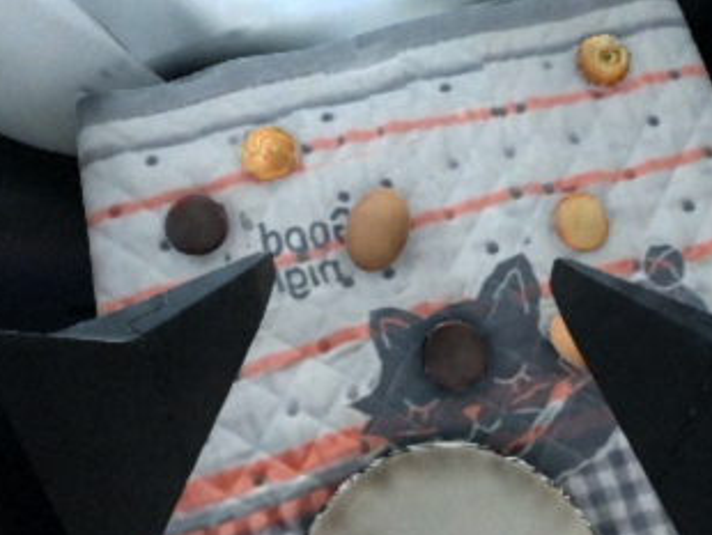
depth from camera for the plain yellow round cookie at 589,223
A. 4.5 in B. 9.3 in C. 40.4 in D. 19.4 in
B
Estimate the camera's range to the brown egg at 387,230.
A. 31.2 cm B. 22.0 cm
B
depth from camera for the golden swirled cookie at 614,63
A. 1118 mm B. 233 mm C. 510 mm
B
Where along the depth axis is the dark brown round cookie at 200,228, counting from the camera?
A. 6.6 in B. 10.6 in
B
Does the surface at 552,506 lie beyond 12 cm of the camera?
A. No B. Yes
B
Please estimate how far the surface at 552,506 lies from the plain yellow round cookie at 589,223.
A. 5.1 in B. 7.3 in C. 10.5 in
B
